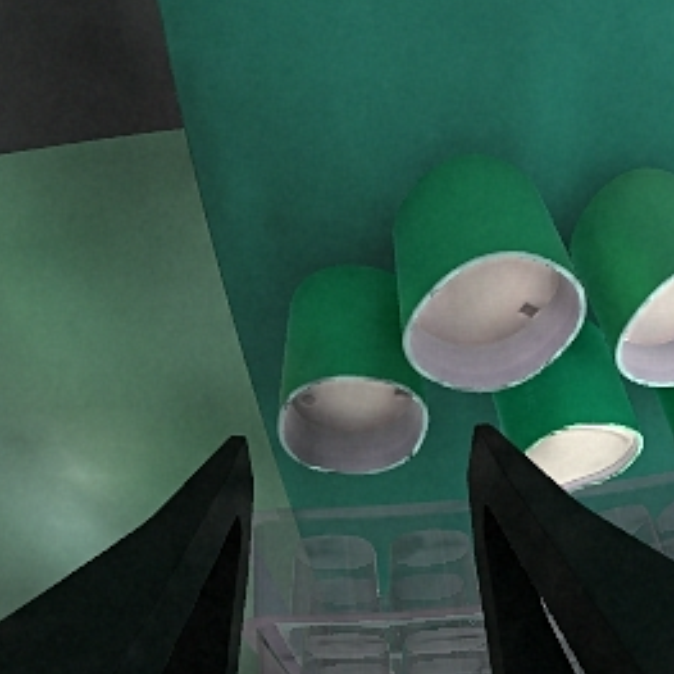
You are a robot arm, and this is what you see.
Determine whether the green pod seen at <524, 290> is wider than 2.4 in. Yes or no?
Answer: No.
What's the camera's distance to the green pod seen at <524, 290>? A rough figure will do. Reply in plain English.
Answer: From the look of it, the green pod seen at <524, 290> is 4 in from the camera.
